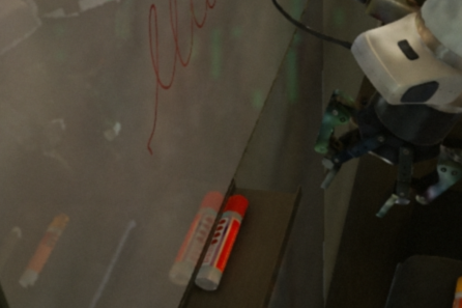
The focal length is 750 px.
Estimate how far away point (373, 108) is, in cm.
67.8
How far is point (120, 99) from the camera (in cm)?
53.5
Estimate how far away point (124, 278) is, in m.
0.58
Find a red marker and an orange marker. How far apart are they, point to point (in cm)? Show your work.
Red marker: pixel (229, 228), depth ≈ 79.3 cm
Orange marker: pixel (458, 304), depth ≈ 87.0 cm
Offset across the image ≈ 28.3 cm
Depth offset = 87.0 - 79.3 = 7.7 cm
Distance = √(offset across the image² + depth offset²) = √(28.3² + 7.7²) = 29.3 cm
